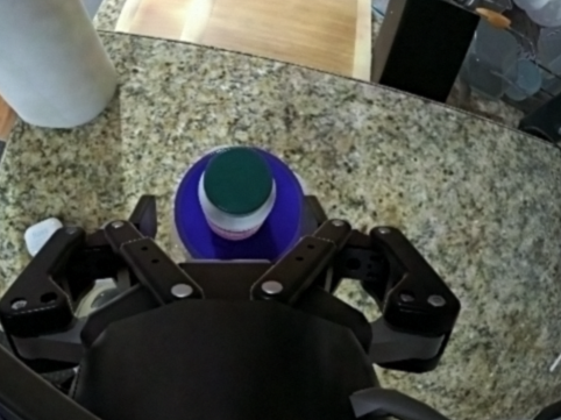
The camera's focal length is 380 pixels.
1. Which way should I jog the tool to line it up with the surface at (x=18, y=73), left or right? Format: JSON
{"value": "left"}
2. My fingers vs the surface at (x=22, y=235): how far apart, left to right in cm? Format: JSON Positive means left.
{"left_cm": 29.4}
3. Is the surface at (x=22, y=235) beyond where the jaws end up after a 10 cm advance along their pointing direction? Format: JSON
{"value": true}
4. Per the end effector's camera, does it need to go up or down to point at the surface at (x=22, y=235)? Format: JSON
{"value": "down"}
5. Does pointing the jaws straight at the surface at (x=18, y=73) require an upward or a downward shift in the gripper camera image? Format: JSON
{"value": "up"}
